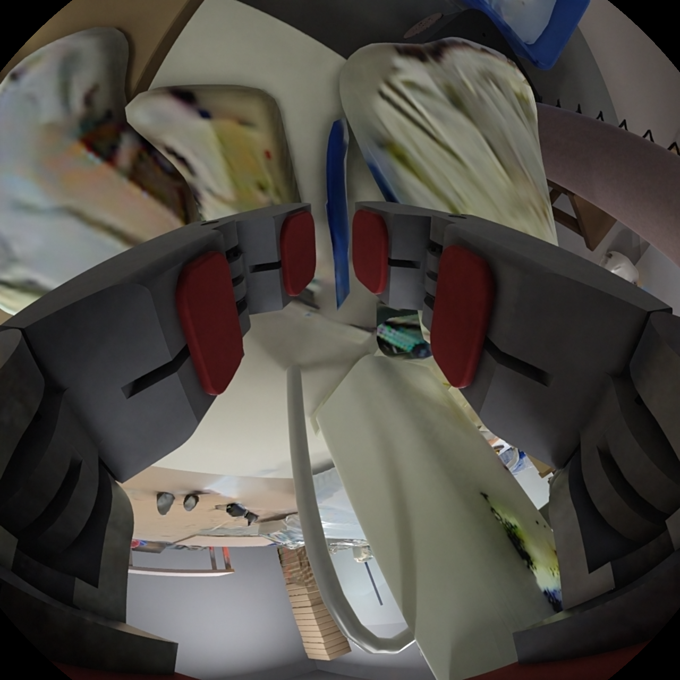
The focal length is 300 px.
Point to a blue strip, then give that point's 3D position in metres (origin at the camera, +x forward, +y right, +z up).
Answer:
(340,271), at (0.166, 0.000, 0.039)

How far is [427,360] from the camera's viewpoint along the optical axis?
30.6 centimetres

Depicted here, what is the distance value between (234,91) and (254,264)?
10.4 cm

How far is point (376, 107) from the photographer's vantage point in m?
0.126

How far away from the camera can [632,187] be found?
228 millimetres

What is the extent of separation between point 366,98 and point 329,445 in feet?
0.910

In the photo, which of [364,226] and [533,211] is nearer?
[364,226]

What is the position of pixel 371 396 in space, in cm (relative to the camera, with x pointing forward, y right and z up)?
(24.9, 2.6, -4.8)

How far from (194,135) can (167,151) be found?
0.051 feet

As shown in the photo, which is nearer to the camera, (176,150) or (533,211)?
(176,150)

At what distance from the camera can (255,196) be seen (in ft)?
0.472

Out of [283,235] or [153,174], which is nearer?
[283,235]

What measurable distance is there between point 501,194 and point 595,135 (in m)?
0.373

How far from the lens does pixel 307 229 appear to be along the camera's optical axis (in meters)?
0.113

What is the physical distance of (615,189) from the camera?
26.0 centimetres

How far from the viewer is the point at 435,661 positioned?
0.116 m

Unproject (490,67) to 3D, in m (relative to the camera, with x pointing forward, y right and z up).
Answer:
(0.136, 0.112, 0.204)

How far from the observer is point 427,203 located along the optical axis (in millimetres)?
151
